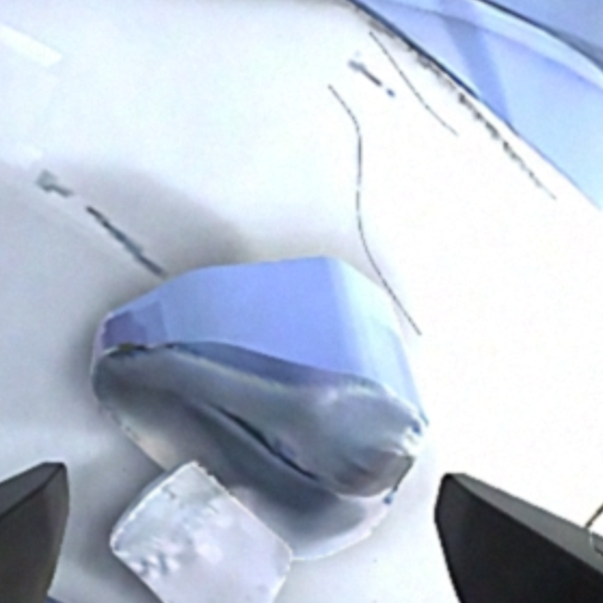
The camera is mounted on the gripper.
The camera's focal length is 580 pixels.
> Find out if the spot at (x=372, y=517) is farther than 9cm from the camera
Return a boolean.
true
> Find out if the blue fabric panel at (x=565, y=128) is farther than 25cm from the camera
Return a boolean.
false
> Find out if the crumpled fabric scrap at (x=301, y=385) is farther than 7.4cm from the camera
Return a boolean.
true
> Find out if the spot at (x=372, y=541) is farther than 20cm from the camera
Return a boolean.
false
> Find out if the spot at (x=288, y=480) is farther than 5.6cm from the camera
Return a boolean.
true
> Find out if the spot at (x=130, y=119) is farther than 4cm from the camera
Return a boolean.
true
